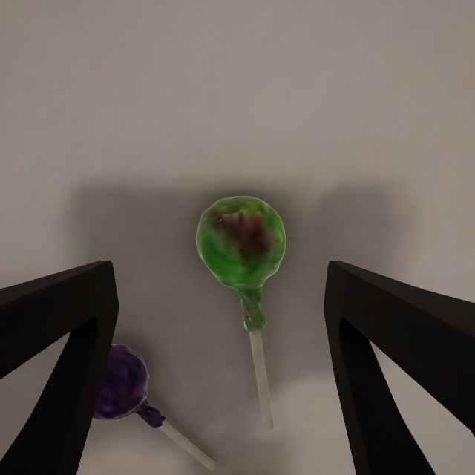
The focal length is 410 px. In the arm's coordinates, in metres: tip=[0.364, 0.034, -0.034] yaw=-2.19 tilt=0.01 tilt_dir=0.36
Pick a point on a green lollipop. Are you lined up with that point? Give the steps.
Green lollipop: pixel (246, 251)
Going straight down, the gripper lands at: (223, 255)
Error right in the image ≈ 0.006 m
Error up in the image ≈ 0.002 m
Image right, in the arm's axes = (cos(yaw), sin(yaw)) = (cos(-2.19), sin(-2.19)) = (-0.580, -0.814)
Image up, in the arm's axes = (-sin(yaw), cos(yaw)) = (0.814, -0.580)
Move = error right × image right + error up × image up = 0.006 × (-0.580, -0.814) + 0.002 × (0.814, -0.580) = (-0.002, -0.006) m
New position = tip + move = (0.364, 0.034) + (-0.002, -0.006) = (0.362, 0.028) m
Length of the move = √((-0.002)² + (-0.006)²) = 0.006 m
Lined up (within 0.02 m)? 0.006 < 0.02, so yes
